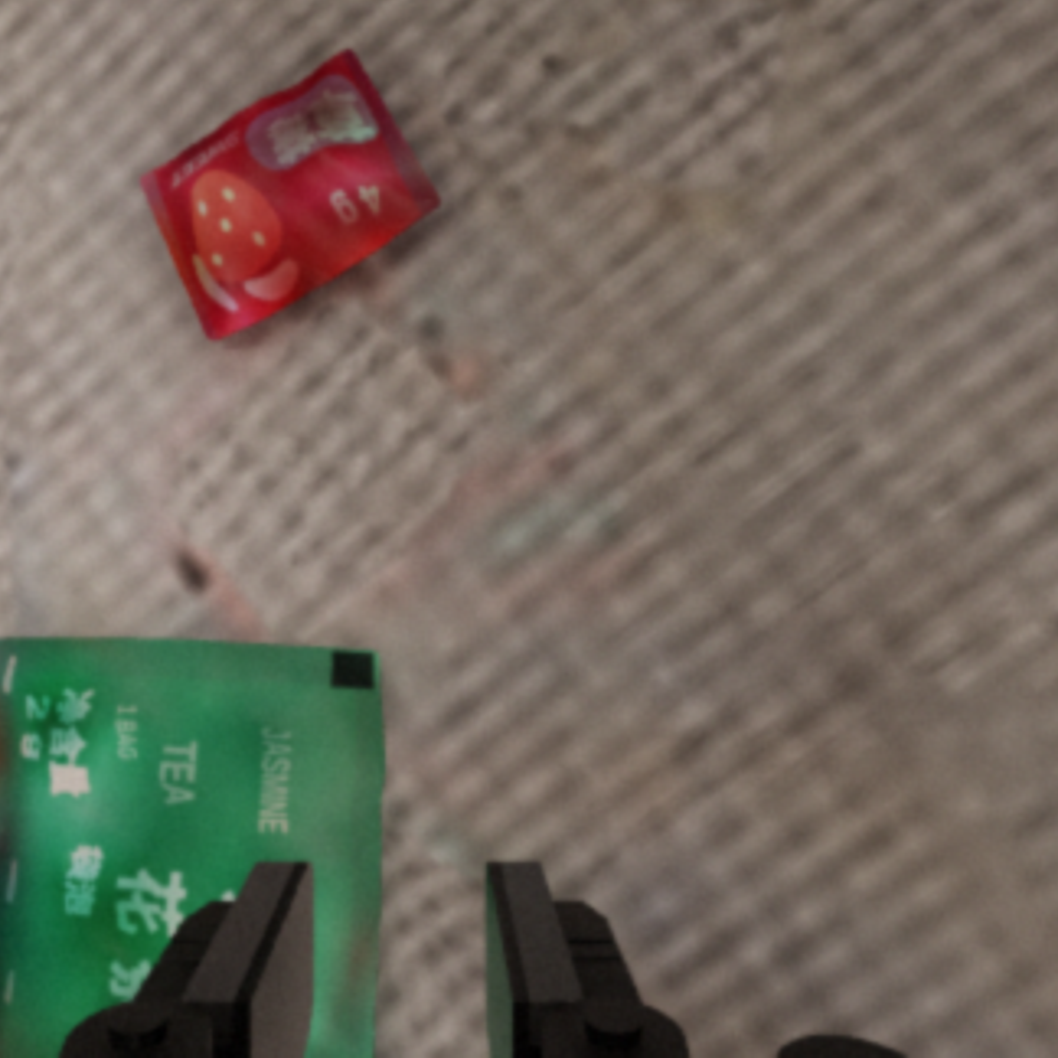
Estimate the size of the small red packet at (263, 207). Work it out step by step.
True size: about 5.5 cm
Edge pixels: (173, 261), (398, 129)
Size in pixels = sqrt((398 - 173)^2 + (261 - 129)^2) = 261 px
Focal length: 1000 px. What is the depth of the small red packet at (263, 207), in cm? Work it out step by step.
Distance from the camera = focal length * true size / size in pixels = 1000 * 5.5 / 261 = 21.1 cm
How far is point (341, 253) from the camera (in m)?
0.20
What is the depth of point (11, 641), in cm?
21.8
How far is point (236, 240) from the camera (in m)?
0.21
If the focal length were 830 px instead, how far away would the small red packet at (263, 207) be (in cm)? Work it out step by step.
Distance from the camera = focal length * true size / size in pixels = 830 * 5.5 / 261 = 17.5 cm
